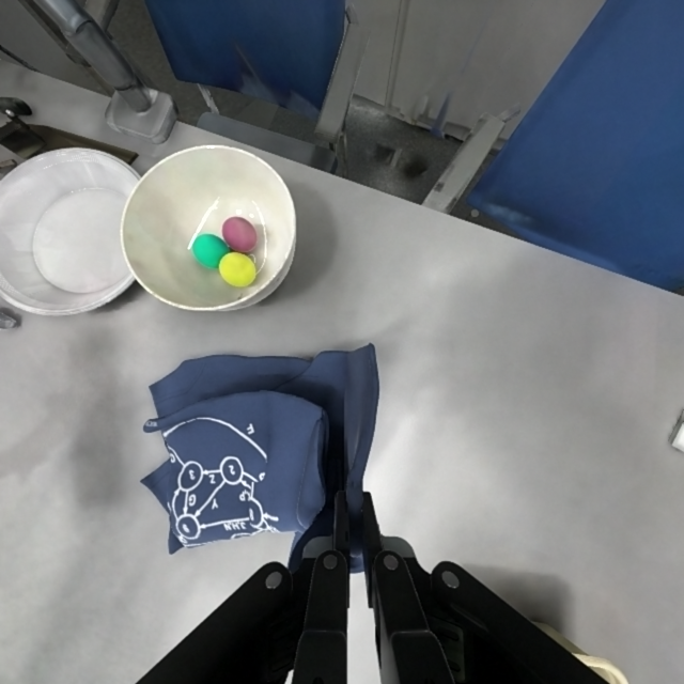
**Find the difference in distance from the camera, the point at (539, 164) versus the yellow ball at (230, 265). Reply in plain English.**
Seen from the camera, the point at (539, 164) lies further off than the yellow ball at (230, 265) by about 179 millimeters.

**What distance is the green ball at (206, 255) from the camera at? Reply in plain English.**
The green ball at (206, 255) sits 230 millimeters from the camera.

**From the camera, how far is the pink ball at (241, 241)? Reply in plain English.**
From where the picture was taken, the pink ball at (241, 241) is about 236 millimeters away.

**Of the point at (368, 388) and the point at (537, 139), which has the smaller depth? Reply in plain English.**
For the point at (368, 388) versus the point at (537, 139), closer to the camera is the point at (368, 388).

